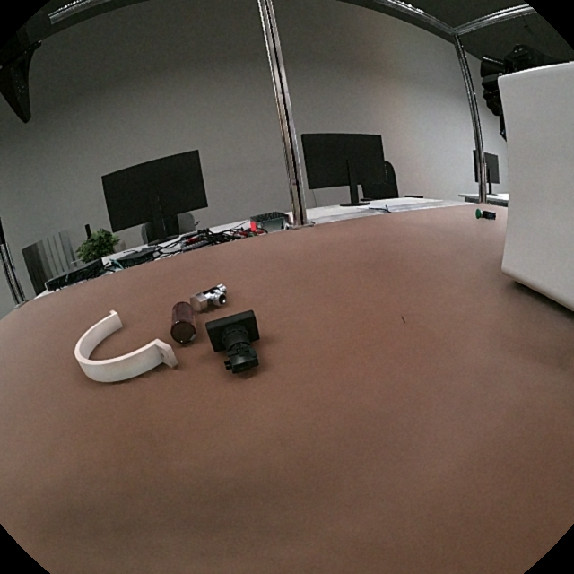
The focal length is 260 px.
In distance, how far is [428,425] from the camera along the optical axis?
134 millimetres

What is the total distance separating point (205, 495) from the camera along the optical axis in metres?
0.11

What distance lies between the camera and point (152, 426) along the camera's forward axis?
6.40 inches

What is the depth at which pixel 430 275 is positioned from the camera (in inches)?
13.83

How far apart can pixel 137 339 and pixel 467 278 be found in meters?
0.48

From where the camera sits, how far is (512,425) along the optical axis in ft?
0.35

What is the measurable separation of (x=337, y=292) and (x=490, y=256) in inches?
13.15

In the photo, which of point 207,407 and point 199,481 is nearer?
point 199,481

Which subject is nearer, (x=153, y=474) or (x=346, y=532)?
(x=346, y=532)

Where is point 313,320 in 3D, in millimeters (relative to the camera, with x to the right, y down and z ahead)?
(30, 38, 288)

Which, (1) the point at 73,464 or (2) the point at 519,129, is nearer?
(1) the point at 73,464

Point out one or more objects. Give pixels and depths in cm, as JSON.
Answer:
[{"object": "white curved bracket", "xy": [150, 352], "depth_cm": 23.1}, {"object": "black rectangular-headed fixture", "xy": [235, 334], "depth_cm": 23.4}, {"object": "silver metal fitting", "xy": [220, 293], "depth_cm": 35.2}, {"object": "dark brown cylinder", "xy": [179, 317], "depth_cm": 27.4}]

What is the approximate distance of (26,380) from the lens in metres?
0.21

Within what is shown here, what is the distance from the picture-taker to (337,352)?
0.744ft

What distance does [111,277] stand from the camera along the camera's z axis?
0.68 meters

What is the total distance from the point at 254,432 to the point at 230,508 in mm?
58

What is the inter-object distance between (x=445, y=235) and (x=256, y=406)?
0.62 meters

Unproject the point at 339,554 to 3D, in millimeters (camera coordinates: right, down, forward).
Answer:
(25, 127, 72)
